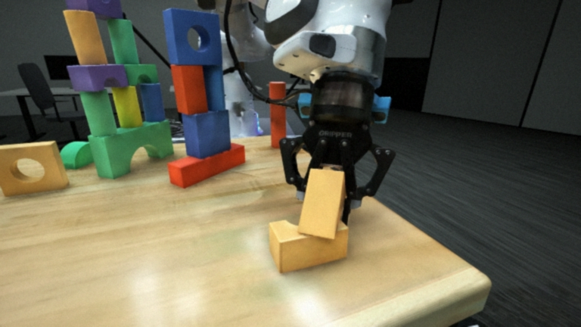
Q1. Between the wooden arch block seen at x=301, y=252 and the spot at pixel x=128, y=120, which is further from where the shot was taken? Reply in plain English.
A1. The farther one is the spot at pixel x=128, y=120.

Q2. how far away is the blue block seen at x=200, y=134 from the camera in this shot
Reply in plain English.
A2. Its depth is about 45 cm.

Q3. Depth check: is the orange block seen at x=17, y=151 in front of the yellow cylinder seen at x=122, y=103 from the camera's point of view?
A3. Yes.

